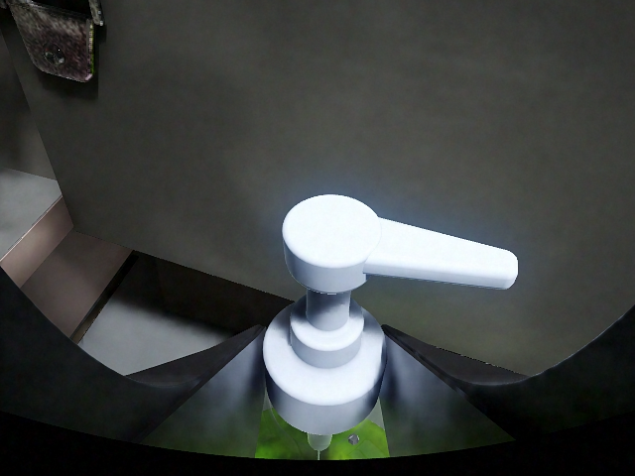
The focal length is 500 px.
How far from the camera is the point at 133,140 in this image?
165 millimetres

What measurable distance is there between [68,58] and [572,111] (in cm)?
13.7

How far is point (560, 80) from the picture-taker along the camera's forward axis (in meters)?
0.11

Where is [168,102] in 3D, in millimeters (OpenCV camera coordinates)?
(-45, -41, 150)

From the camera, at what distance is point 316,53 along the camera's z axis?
12.4 cm

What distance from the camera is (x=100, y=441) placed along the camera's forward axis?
0.052ft

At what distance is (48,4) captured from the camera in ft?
0.45

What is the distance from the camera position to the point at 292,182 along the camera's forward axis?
0.16 meters

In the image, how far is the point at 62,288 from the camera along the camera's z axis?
0.27 m

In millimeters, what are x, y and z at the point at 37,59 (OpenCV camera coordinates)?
(-84, -54, 150)

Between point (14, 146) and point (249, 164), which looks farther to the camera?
point (14, 146)

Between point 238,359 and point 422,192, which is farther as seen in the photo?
point 422,192

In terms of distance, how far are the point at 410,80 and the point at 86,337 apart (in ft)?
0.81

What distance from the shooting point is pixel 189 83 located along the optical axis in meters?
0.14

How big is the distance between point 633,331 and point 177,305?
29.8 centimetres

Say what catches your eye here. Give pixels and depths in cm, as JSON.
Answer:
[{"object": "soap bottle", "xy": [320, 242], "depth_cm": 8.4}]

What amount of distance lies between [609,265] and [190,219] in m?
0.14
